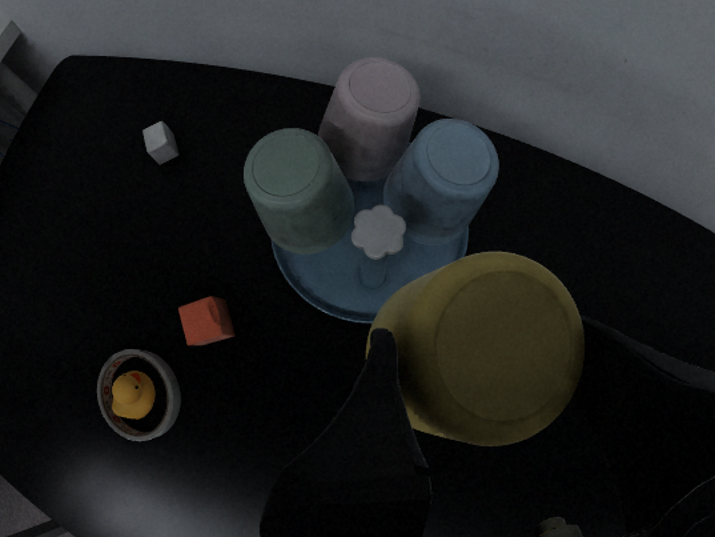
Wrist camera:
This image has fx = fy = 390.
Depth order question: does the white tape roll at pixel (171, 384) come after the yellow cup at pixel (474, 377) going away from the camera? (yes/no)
yes

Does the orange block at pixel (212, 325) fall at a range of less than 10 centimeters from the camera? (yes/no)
no

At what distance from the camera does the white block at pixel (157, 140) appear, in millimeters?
Roughly 353 millimeters.

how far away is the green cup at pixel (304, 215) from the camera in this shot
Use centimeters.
Looks like 23.8 centimeters.

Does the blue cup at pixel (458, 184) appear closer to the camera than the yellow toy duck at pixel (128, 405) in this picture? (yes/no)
yes

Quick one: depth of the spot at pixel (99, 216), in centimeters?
I'd say 37.1 centimeters.

